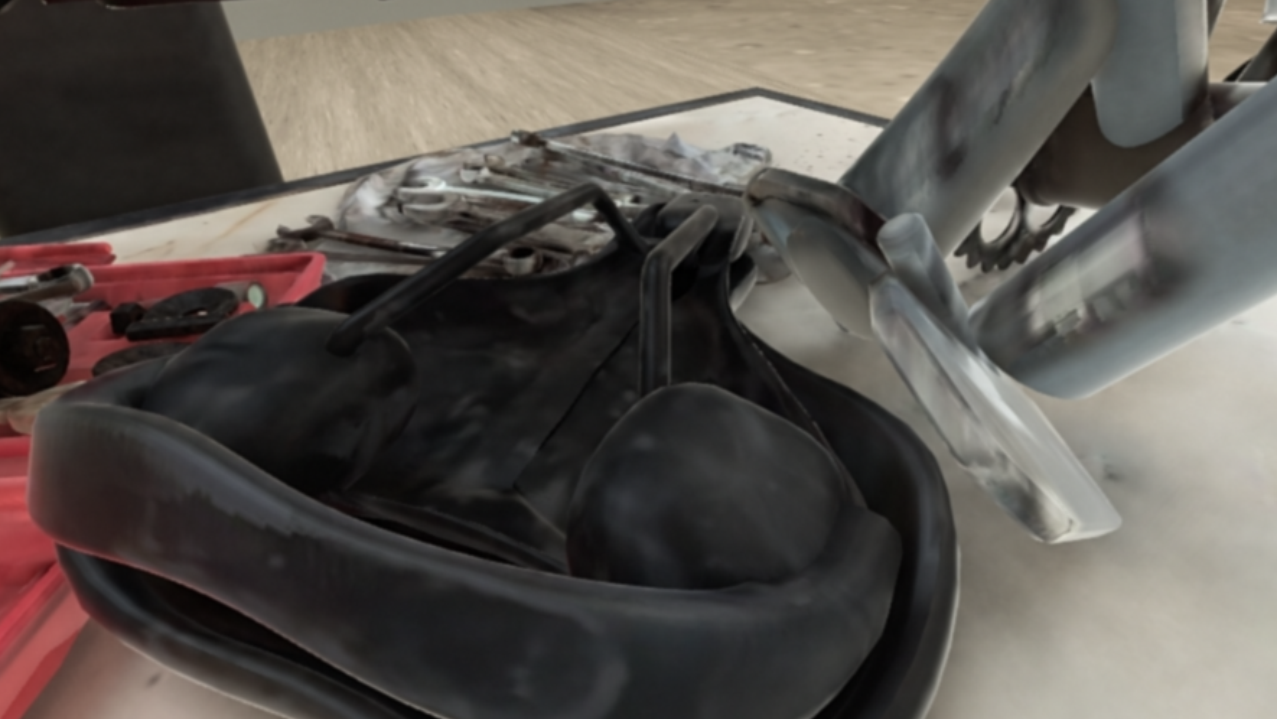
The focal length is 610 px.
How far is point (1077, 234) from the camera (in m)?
0.120
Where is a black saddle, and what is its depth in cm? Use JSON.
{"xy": [739, 614], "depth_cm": 8.0}
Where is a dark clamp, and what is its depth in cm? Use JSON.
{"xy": [162, 328], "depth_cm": 22.2}
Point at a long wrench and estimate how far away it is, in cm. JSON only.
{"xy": [296, 243], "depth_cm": 31.7}
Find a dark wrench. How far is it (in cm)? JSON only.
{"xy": [313, 233], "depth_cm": 32.6}
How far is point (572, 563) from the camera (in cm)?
10.4
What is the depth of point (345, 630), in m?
0.076
